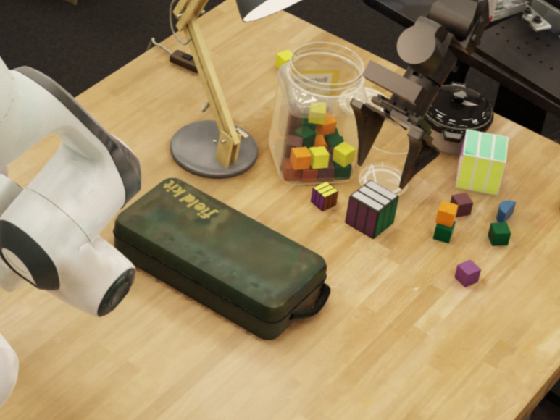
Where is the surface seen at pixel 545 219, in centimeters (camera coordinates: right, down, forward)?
(41.8, 1.4, 230.2)

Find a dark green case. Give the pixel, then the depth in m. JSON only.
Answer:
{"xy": [214, 271], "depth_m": 2.030}

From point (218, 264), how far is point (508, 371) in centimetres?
42.9

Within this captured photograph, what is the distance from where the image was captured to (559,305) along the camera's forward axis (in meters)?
2.153

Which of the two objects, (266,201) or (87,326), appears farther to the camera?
(266,201)

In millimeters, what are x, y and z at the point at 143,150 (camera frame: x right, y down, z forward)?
(-217, -95, 2328)

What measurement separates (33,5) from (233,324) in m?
2.042

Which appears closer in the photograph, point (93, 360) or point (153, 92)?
point (93, 360)

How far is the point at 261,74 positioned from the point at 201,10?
332 mm

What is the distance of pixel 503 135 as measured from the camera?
2461 mm

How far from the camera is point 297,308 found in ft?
6.698

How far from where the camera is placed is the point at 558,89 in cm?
248.7

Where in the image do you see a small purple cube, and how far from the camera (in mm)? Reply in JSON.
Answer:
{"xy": [467, 272], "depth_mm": 2147}

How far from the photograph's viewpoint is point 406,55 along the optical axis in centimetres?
207.0

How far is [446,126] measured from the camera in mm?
2365

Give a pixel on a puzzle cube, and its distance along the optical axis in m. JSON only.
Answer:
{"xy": [361, 213], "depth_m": 2.210}

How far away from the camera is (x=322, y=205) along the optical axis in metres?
2.252

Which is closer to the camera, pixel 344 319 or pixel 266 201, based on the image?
pixel 344 319

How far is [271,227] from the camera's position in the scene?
221.9 centimetres

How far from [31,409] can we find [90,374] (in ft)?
0.322
